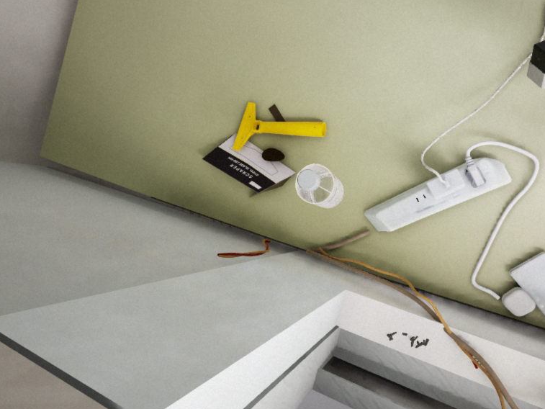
Next, the distance between the clear water bottle at pixel x=329, y=198 and pixel x=268, y=110. Measure in cm. Leave out the unit.
29.6
What's the range from the camera to the brown cable at pixel x=412, y=296, in cm? Leave out the unit.
65.7
Give me the range from the camera to pixel x=353, y=150. Measure in cm. Leave out the unit.
80.6
What's the distance to pixel x=5, y=345 from the camera position, in cm? Leave out the unit.
29.1
Tell me which of pixel x=315, y=14 and the clear water bottle at pixel x=329, y=198 is more distant from the lens.
pixel x=315, y=14
When you look at this picture and think about how far things are from the camera, which would you say is nearer, pixel x=1, y=9 or pixel x=268, y=110?
pixel x=268, y=110
